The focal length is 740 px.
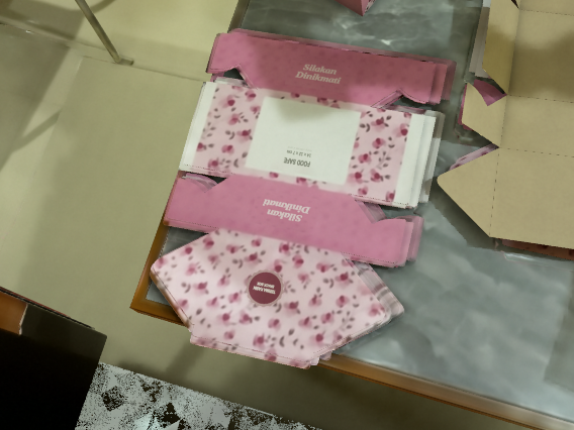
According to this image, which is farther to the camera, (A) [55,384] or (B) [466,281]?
(A) [55,384]

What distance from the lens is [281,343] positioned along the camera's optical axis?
799 mm

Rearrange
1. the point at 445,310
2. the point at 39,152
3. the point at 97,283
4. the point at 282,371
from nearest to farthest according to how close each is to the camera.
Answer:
the point at 445,310
the point at 282,371
the point at 97,283
the point at 39,152

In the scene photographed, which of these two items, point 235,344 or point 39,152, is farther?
point 39,152

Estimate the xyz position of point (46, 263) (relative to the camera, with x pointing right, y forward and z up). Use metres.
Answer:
(-0.537, 1.647, -0.110)

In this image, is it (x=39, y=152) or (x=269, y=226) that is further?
(x=39, y=152)

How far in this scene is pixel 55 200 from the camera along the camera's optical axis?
169.3 centimetres

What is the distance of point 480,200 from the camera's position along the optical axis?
0.81m

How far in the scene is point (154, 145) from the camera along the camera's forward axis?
1.70 meters

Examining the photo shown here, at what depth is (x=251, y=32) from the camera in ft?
3.06

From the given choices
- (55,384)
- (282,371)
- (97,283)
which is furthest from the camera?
(97,283)

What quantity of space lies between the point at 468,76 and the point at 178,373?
930 mm

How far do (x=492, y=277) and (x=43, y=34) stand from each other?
1.42 meters

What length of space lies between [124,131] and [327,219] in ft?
3.30

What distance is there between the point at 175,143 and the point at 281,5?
80.1cm

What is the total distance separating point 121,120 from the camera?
173.5 cm

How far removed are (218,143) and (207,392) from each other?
78.0 cm

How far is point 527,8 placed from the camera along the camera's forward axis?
2.926 ft

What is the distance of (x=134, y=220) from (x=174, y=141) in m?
0.20

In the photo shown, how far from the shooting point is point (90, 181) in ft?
5.57

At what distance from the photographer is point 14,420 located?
4.156ft

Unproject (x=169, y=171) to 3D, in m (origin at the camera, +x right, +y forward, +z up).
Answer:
(-0.268, 1.679, 0.100)

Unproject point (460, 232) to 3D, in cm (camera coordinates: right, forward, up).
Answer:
(19.3, 82.5, -2.0)
